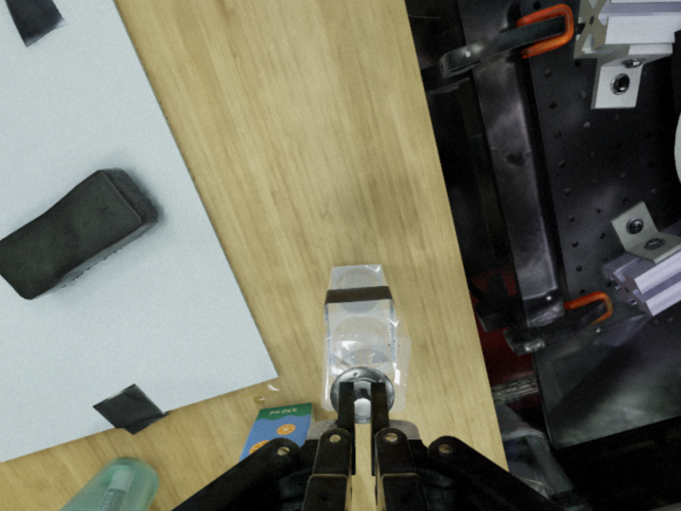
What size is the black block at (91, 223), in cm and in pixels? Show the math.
Physical size ≈ 12.9 cm
Endpoints: (7, 283), (139, 189)
Size in pixels = sqrt((139 - 7)^2 + (283 - 189)^2) = 162 px
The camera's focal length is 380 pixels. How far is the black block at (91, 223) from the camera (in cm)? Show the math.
Depth = focal length * physical size / size in pixels = 380 * 12.9 / 162 = 30.3 cm
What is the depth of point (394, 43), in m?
0.290
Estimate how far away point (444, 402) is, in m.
0.380
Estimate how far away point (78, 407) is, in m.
0.366
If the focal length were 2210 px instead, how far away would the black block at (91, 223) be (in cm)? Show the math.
Depth = focal length * physical size / size in pixels = 2210 * 12.9 / 162 = 176.0 cm
